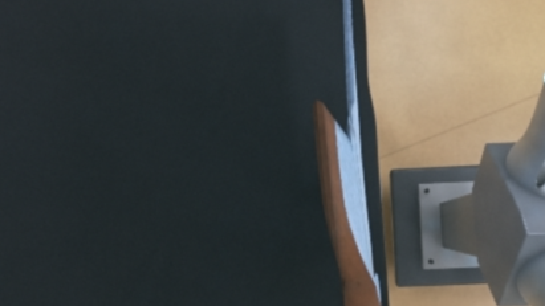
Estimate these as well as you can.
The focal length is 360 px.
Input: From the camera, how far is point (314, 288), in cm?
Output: Estimated at 56.6 centimeters.
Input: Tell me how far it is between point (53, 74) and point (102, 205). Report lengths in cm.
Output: I get 25.6 centimeters.
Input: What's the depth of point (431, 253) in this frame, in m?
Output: Roughly 1.038 meters from the viewpoint.
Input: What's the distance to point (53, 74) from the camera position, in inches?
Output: Looks like 30.1 inches.
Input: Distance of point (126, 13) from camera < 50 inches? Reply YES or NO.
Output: YES
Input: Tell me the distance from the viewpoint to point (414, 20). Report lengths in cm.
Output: 139.8 centimeters from the camera.
